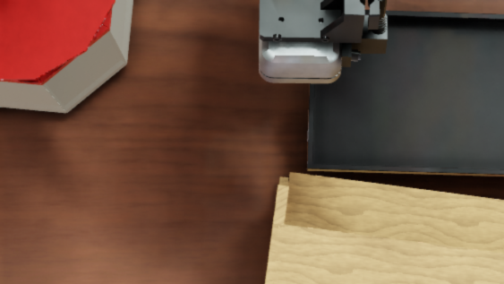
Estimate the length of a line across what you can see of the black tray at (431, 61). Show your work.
True size ~ 9.1 cm
Edges: (436, 174), (440, 11)
Size in pixels = sqrt((440 - 436)**2 + (174 - 11)**2) = 163 px
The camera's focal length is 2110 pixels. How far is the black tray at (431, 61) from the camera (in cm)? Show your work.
Depth = focal length * true size / size in pixels = 2110 * 9.1 / 163 = 117.8 cm
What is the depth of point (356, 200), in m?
1.155
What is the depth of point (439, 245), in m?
1.101
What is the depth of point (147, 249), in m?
1.199
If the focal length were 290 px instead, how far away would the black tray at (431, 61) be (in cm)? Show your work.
Depth = focal length * true size / size in pixels = 290 * 9.1 / 163 = 16.2 cm
